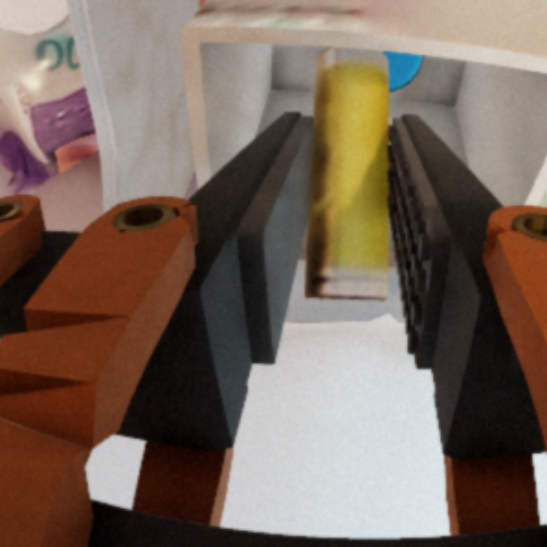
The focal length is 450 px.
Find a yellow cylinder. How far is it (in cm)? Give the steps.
Position in the image: (355, 263)
Edges: (312, 172), (387, 176)
Span in pixels = √((387 − 312)² + (176 − 172)²) = 75 px
Actual span ≈ 1.7 cm
Distance = focal length × actual span ÷ span in pixels = 450 × 1.7 ÷ 75 = 10.2 cm
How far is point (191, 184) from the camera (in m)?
0.159
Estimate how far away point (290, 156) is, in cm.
7.4
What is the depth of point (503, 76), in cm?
12.3
